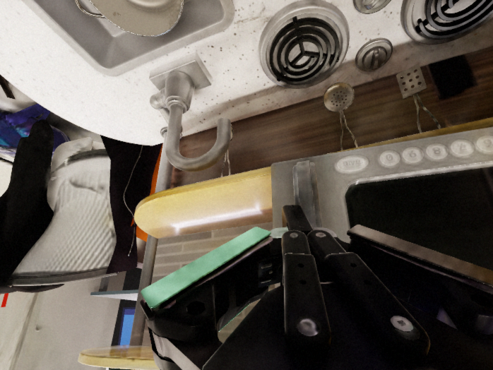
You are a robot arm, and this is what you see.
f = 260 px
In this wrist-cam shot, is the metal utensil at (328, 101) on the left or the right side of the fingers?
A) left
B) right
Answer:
B)
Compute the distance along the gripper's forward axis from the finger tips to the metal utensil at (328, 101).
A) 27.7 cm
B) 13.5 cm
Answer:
A)
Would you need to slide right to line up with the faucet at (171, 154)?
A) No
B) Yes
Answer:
A)
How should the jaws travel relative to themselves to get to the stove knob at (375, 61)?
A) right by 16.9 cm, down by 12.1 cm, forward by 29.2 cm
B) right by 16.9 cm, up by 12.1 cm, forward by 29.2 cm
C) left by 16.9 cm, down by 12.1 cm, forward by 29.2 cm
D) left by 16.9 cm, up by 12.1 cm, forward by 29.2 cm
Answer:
B)
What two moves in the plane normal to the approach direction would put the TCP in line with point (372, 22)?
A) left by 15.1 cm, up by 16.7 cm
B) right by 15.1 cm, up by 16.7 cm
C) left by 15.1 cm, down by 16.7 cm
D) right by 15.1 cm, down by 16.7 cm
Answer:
B)
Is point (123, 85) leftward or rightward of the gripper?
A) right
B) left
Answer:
B)
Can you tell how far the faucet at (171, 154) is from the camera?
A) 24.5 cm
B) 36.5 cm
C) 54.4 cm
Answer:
B)
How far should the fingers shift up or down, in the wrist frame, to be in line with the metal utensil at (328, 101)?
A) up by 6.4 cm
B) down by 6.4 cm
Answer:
A)
